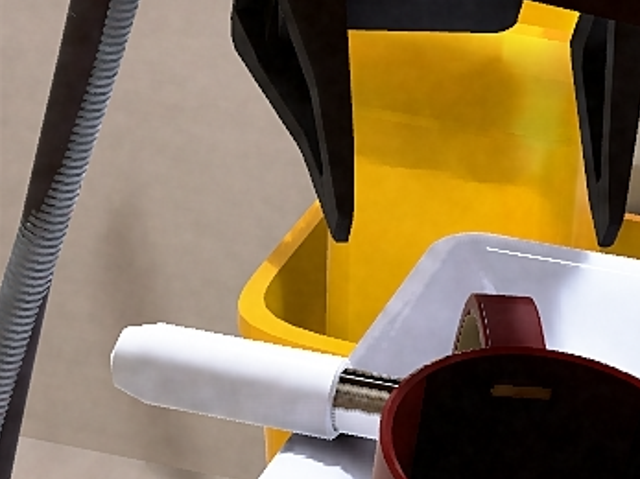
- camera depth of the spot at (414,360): 0.95 metres.
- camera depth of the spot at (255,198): 2.46 metres.
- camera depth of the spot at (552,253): 1.02 metres.
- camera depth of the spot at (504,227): 2.09 metres.
